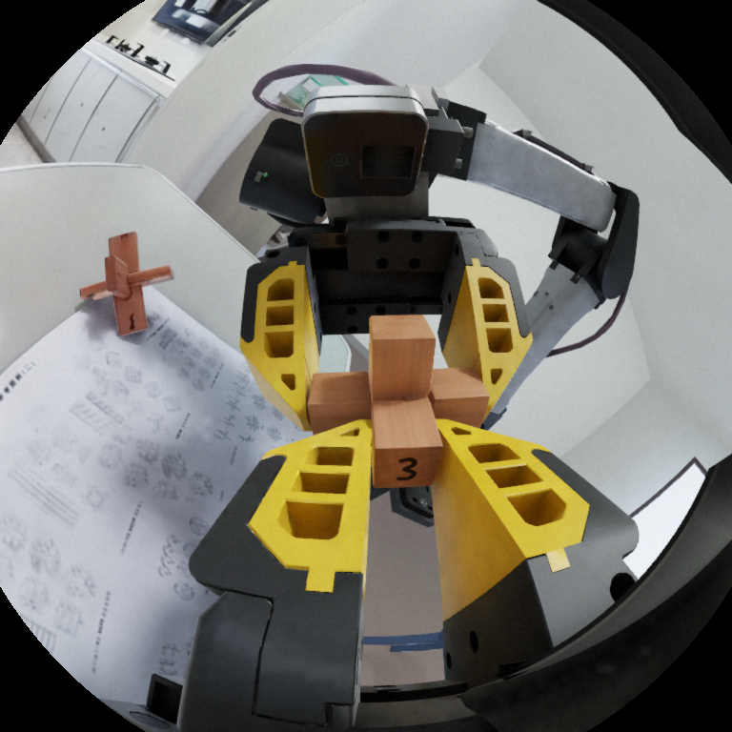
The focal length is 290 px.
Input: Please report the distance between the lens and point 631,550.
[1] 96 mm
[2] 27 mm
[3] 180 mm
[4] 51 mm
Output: [2] 27 mm
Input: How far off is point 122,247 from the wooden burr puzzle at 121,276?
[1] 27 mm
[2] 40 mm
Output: [2] 40 mm
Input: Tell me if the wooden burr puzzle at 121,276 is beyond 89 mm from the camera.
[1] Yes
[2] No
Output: [1] Yes
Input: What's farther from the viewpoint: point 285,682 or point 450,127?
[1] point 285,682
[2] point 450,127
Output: [2] point 450,127
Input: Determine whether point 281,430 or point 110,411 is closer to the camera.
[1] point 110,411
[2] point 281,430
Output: [1] point 110,411
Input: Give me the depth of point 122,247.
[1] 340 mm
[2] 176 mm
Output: [2] 176 mm
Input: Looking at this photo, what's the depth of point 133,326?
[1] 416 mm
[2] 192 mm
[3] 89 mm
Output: [2] 192 mm
